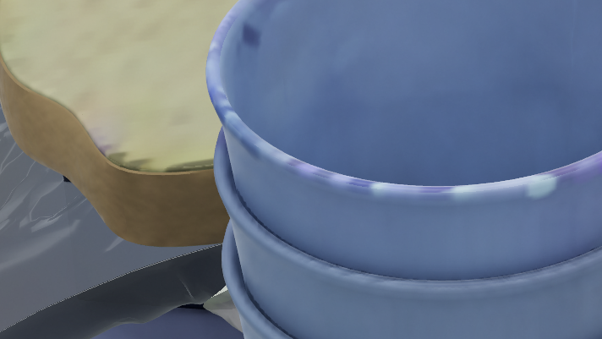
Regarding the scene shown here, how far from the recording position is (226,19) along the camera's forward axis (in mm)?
700

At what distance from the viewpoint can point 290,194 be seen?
26.37 inches

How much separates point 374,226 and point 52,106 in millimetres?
187

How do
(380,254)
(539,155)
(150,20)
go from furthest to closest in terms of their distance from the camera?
(150,20) → (539,155) → (380,254)

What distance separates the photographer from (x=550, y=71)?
0.728m

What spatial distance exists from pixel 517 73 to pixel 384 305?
0.252 feet

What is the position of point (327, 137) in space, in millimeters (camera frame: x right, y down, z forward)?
(5, -6, 731)

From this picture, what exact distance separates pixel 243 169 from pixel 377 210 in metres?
0.031

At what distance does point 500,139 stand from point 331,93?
3.4cm

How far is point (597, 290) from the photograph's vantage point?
0.676 metres

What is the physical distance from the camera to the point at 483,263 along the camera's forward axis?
26.20 inches

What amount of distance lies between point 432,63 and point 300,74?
27mm

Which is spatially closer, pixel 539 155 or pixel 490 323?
pixel 490 323

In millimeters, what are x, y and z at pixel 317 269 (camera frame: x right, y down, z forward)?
(3, 17, 672)

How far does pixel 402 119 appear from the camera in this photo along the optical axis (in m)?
0.737

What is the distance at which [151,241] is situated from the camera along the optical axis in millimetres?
825

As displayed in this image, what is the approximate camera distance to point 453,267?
0.666m

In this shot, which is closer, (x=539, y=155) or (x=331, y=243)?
(x=331, y=243)

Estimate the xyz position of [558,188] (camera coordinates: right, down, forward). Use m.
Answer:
(0.042, 0.003, 0.658)

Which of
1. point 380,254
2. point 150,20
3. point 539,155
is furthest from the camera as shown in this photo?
point 150,20

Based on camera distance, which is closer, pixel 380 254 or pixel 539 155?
pixel 380 254

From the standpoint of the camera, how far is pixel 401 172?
74.2 cm
